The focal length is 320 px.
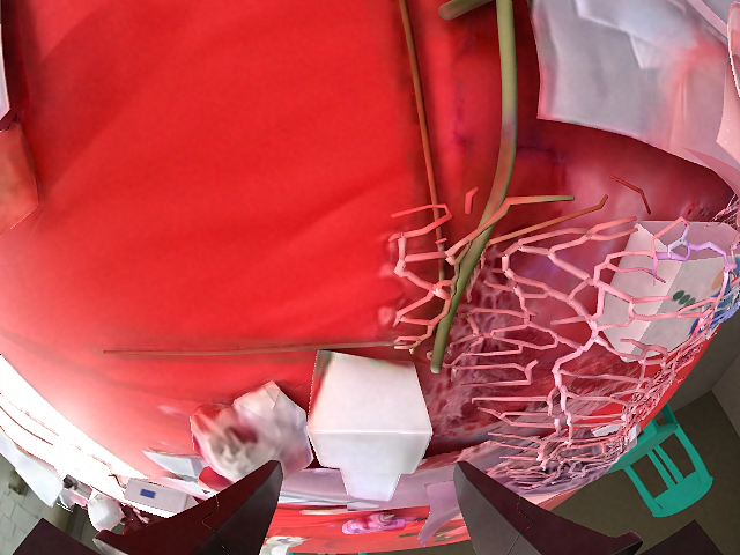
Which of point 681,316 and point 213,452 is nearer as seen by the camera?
point 681,316

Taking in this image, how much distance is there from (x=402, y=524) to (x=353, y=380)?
42.6 cm

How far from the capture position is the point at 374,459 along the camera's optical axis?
126 millimetres

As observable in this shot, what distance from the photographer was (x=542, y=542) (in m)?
0.052

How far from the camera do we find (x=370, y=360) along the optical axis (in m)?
0.153

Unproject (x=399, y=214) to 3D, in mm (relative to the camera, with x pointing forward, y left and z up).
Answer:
(107, -10, 21)

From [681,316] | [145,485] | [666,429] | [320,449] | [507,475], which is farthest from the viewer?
[666,429]

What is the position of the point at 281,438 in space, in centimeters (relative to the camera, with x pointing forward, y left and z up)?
(16.9, 5.2, -9.6)

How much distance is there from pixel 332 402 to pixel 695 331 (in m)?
0.151

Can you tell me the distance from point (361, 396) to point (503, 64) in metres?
0.133

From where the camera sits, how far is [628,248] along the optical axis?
0.397 feet

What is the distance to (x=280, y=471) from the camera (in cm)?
11.0

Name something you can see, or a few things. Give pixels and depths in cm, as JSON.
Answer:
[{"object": "long thin rod", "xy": [420, 97], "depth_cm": 8.8}, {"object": "long brown stem", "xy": [137, 352], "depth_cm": 14.8}, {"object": "pink branching mesh", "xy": [666, 380], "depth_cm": 9.4}, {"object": "green stem", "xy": [508, 115], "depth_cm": 8.4}]

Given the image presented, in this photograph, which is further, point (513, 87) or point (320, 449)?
point (320, 449)

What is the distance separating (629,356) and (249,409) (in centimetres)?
19.3

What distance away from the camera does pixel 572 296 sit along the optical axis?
4.11 inches

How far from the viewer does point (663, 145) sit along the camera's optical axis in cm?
7.6

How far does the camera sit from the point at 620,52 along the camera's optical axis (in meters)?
0.065
